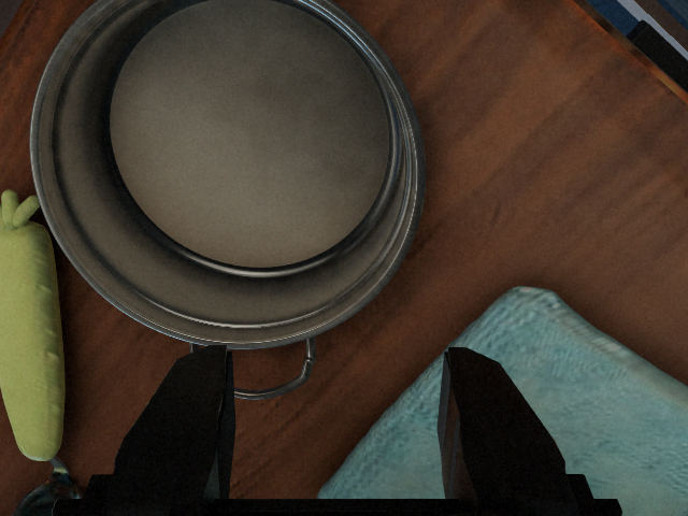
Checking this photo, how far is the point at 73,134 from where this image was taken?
8.65 inches

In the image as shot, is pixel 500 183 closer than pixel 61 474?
Yes

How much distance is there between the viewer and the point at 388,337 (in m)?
0.26

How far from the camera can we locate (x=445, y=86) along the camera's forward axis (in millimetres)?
222

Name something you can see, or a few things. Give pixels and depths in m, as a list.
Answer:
- silver metal bowl (159, 143): 0.234 m
- spoon (28, 402): 0.262 m

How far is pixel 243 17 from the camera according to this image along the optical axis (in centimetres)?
21.7

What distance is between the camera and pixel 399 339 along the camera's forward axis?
257 millimetres

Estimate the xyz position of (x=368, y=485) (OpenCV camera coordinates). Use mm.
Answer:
(8, 74, 267)

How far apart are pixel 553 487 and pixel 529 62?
120mm

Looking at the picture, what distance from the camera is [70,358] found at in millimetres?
271

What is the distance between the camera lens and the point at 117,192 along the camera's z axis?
0.24 m

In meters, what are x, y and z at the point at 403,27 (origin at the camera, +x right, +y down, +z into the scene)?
(0.016, -0.060, 0.216)

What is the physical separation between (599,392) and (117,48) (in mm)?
169

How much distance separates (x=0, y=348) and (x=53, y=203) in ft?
0.21

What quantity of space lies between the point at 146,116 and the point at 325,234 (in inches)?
2.39

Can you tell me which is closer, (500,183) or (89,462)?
(500,183)

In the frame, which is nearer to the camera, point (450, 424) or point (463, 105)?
point (450, 424)

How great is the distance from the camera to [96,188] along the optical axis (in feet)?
0.76
